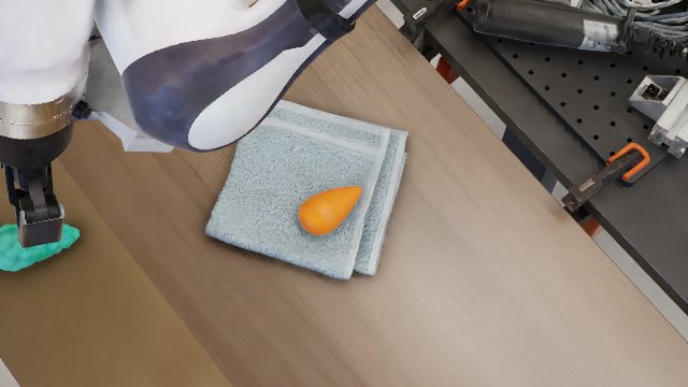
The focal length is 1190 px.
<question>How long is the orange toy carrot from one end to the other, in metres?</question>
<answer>0.06 metres.</answer>
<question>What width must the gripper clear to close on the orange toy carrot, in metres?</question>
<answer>0.04 metres.</answer>
